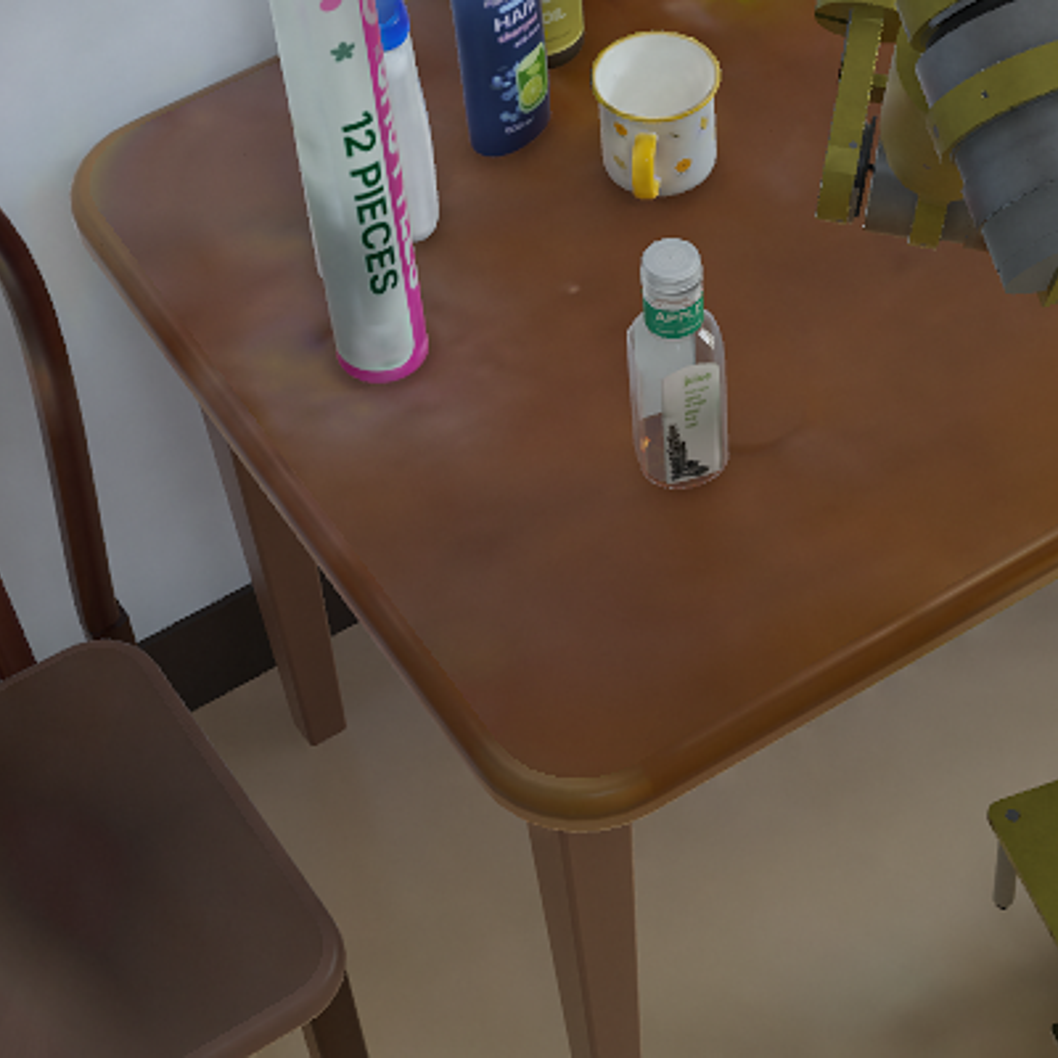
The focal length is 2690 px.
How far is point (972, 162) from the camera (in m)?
1.297
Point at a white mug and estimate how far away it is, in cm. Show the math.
Location: (641, 136)
Opposite edges: (601, 115), (713, 115)
Apparent size = 713 - 601 = 112 px
Actual size ~ 8.7 cm
Depth = focal length * actual size / apparent size = 2690 * 8.7 / 112 = 209.0 cm
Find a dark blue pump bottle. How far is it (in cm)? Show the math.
Location: (501, 40)
Opposite edges: (460, 80), (547, 71)
Apparent size = sqrt((547 - 460)**2 + (80 - 71)**2) = 87 px
Actual size ~ 7.0 cm
Depth = focal length * actual size / apparent size = 2690 * 7.0 / 87 = 216.4 cm
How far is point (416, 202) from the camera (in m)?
2.086
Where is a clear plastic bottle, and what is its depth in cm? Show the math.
Location: (678, 424)
Opposite edges: (630, 391), (727, 384)
Apparent size = sqrt((727 - 630)**2 + (391 - 384)**2) = 97 px
Actual size ~ 6.9 cm
Depth = focal length * actual size / apparent size = 2690 * 6.9 / 97 = 191.4 cm
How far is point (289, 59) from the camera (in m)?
1.786
